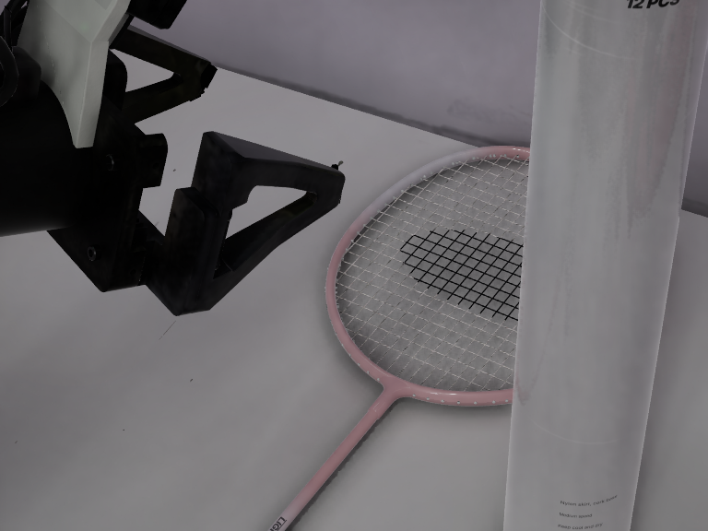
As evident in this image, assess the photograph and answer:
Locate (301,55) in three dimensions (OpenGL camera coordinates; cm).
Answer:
(-3.8, 15.5, -112.1)

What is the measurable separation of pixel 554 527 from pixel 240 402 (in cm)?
22.4

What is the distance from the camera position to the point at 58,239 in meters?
0.58

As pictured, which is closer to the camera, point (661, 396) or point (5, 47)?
point (5, 47)

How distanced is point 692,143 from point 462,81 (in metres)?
0.17

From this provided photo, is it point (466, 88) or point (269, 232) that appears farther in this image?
point (466, 88)

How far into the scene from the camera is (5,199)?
0.53 metres

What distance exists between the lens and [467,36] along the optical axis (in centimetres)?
103.7

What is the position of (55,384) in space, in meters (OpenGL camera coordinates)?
(-0.177, -0.071, -0.904)

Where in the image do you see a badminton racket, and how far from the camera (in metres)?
(472,399), 0.872 metres

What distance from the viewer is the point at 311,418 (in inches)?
34.65

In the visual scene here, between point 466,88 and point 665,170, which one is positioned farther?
point 466,88

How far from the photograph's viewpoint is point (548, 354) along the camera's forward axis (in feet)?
2.22

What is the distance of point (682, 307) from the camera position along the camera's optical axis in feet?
3.09

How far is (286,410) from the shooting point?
88.5 cm

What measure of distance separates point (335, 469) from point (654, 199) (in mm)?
297

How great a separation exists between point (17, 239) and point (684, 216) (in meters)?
0.44

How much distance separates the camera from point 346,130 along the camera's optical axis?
3.557 feet
